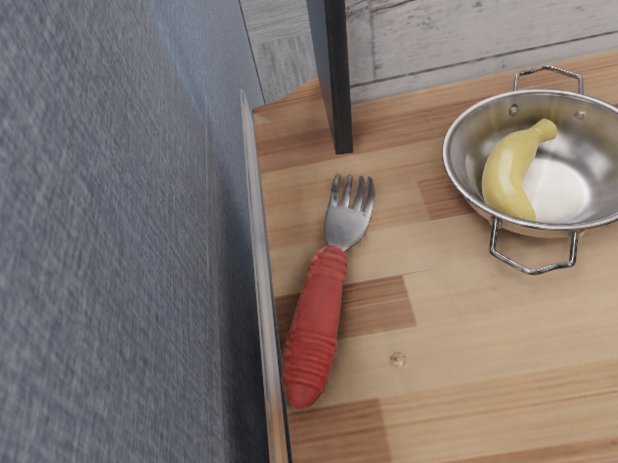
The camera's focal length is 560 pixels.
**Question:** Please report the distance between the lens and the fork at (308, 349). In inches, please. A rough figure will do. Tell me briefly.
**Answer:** I'd estimate 10 inches.

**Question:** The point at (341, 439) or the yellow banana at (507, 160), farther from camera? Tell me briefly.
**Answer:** The yellow banana at (507, 160) is deeper.

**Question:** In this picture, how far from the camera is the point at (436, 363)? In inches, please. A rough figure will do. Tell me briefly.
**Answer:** Depth: 10 inches.

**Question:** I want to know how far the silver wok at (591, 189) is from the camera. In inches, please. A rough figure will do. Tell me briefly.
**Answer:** It's 12 inches away.

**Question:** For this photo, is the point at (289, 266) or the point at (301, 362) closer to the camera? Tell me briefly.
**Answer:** It's the point at (301, 362).

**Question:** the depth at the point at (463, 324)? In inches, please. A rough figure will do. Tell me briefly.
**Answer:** Close to 11 inches.

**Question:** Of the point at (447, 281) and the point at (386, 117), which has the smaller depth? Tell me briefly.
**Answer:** The point at (447, 281) is closer.

